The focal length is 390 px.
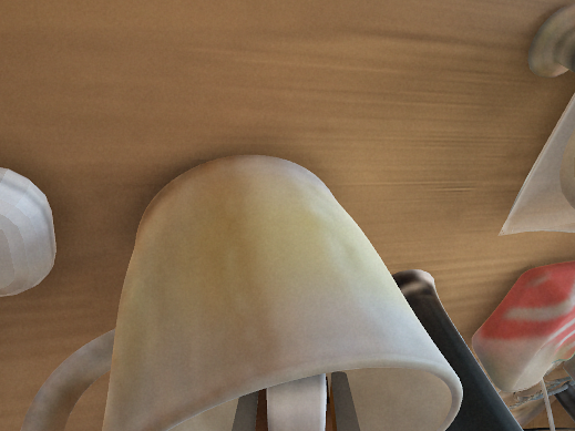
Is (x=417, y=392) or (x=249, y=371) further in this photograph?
(x=417, y=392)

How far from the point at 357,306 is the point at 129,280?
0.062m

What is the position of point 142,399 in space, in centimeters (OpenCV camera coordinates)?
(-2.6, 3.3, 7.1)

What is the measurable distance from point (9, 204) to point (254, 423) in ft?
0.279

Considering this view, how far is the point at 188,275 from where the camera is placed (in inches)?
3.43

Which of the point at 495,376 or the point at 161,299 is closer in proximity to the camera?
the point at 161,299

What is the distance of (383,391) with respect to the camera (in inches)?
4.90

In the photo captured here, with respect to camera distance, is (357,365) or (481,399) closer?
(357,365)

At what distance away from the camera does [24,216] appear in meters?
0.108

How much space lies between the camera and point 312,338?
2.76 inches

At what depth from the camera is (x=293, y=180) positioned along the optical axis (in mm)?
119

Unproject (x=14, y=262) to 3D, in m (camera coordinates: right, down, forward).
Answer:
(-0.079, 0.014, 0.114)

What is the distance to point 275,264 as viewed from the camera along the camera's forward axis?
0.278 feet

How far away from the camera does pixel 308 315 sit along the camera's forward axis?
7.4 cm

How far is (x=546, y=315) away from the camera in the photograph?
0.698 feet

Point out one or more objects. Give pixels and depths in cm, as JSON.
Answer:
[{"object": "red striped packet", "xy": [529, 344], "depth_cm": 22.4}, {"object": "small knob", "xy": [564, 45], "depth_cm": 12.5}]

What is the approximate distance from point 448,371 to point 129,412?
6.3 centimetres
